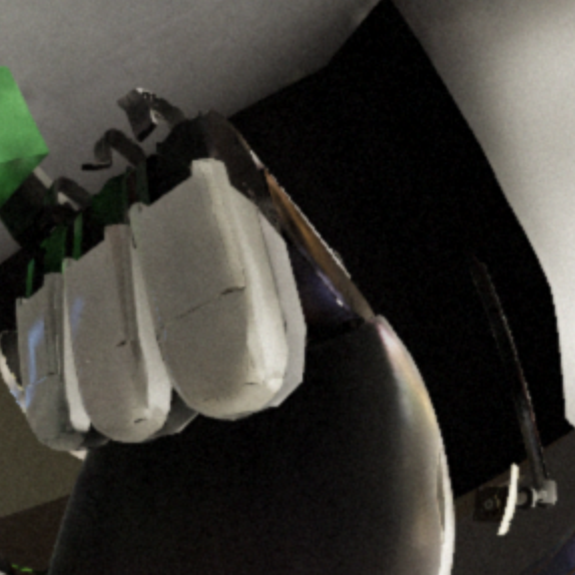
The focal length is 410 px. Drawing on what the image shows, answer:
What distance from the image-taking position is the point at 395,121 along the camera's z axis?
2.172ft

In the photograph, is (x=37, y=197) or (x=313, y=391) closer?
(x=313, y=391)

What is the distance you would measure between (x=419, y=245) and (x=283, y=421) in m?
0.72

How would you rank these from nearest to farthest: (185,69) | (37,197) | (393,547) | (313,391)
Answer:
(393,547) → (313,391) → (37,197) → (185,69)

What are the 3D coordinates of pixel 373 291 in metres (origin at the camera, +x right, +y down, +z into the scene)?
(0.166, 0.009, 0.773)

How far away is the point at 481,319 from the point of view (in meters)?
0.78

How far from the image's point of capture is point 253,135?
2.243 ft

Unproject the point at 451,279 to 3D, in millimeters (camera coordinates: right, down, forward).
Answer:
(323, -12, 754)

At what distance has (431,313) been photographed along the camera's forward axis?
2.568 feet

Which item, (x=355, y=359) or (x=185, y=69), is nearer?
(x=355, y=359)

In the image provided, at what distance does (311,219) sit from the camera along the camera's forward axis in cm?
73.1

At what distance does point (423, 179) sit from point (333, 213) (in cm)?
18.0

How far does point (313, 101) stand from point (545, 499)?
0.68 m

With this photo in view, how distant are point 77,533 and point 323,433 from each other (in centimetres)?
6.1

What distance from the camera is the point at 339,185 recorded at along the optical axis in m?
0.71

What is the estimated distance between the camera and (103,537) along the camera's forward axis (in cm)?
6.6

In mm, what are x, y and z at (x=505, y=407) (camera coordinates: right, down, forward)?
(530, 285, 854)

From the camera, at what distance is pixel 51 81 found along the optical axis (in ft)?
0.50

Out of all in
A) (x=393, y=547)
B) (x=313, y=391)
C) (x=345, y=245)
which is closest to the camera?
(x=393, y=547)

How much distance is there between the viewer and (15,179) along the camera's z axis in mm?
82

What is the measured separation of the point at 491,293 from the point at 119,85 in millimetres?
404

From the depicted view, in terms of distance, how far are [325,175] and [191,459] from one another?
2.222 ft

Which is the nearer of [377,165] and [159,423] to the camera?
[159,423]
